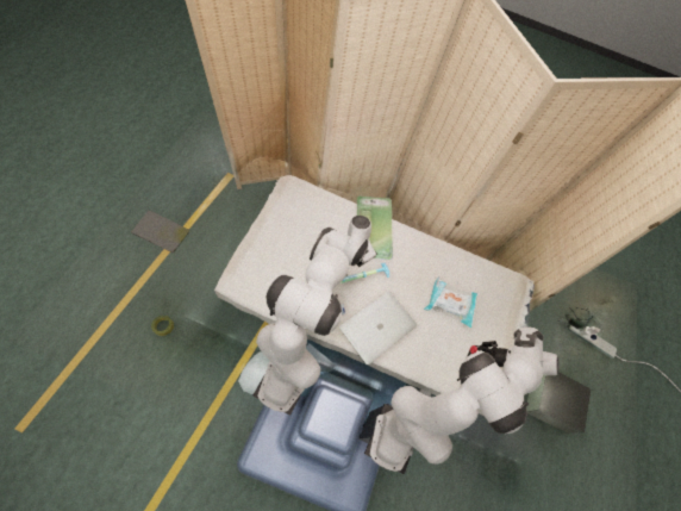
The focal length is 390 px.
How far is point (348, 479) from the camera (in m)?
1.859
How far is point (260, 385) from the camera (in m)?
1.561
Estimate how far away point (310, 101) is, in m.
1.899
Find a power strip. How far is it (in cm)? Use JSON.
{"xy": [585, 334], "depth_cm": 271.1}
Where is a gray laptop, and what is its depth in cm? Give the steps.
Pixel: (366, 329)
Opposite edges: (352, 346), (402, 307)
Size in pixels = √((402 - 352)² + (346 - 307)²) = 63 px
Actual size ≈ 30.0 cm
Depth = focal length · actual size / size in pixels = 390 · 30.0 / 63 = 185.7 cm
